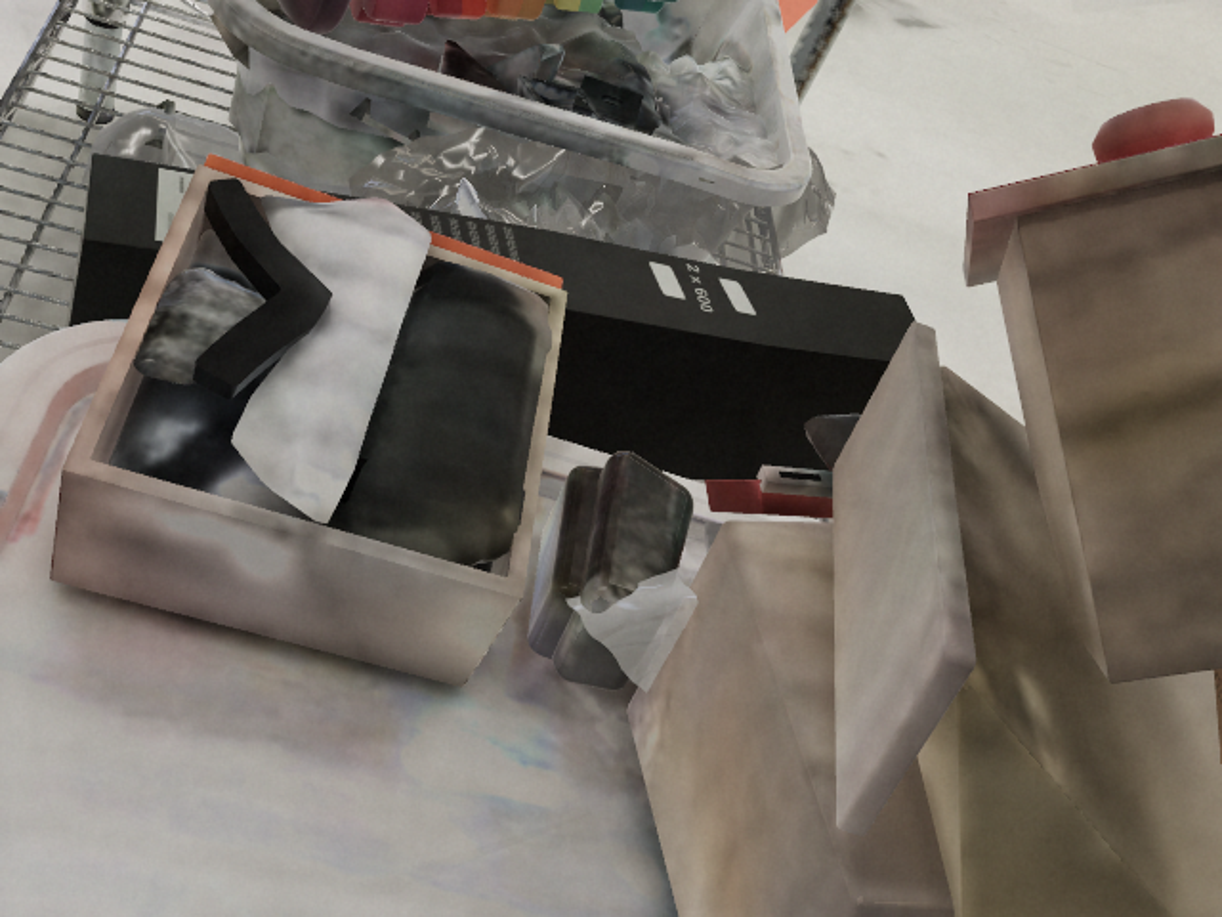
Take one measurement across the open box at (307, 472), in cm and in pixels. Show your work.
Actual span: about 15.0 cm
Opposite edges: (265, 636), (378, 198)
Span in the image = sqrt((378 - 265)^2 + (636 - 198)^2) = 452 px
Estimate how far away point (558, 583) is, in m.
0.425
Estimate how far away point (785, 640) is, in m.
0.361
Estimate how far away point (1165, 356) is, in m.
0.250
